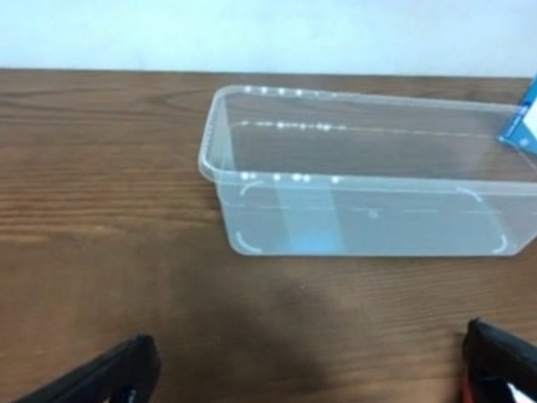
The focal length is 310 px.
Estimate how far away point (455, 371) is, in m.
0.234
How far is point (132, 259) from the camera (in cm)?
26.7
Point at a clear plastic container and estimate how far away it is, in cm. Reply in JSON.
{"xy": [305, 178], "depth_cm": 20.5}
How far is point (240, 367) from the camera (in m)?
0.219
